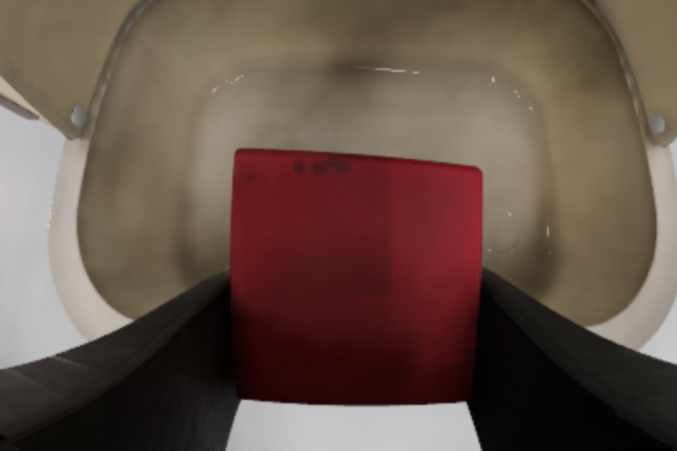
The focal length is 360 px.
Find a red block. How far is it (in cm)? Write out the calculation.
Pixel: (364, 263)
Edges: (231, 275), (480, 283)
Apparent size = √((480 − 231)² + (283 − 275)²) = 249 px
Physical size ≈ 4.8 cm
Distance from the camera = focal length × physical size / apparent size = 360 × 4.8 / 249 = 6.9 cm
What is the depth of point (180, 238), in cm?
26.5
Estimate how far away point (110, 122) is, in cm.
17.4
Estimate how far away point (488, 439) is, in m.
0.06
